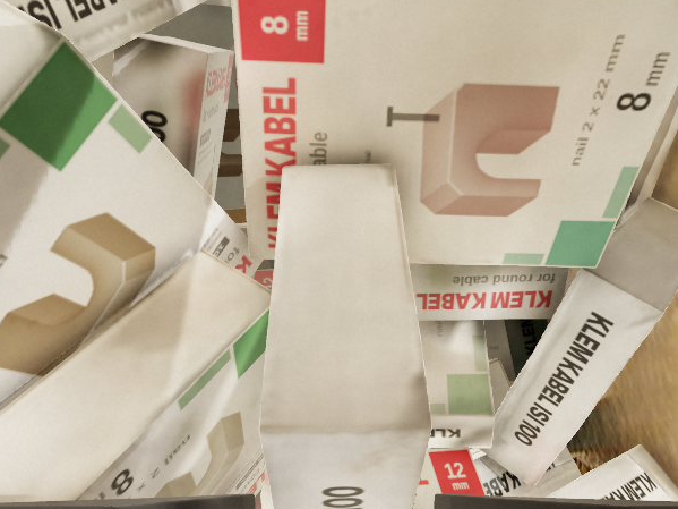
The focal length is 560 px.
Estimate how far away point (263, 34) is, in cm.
10.7
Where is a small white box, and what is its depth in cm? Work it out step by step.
Location: (358, 306)
Edges: (266, 349), (422, 349)
Size in pixels = 422 - 266 = 156 px
Real size: about 2.4 cm
Distance from the camera = focal length * real size / size in pixels = 560 * 2.4 / 156 = 8.6 cm
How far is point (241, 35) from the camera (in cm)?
10.8
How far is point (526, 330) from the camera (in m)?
0.251
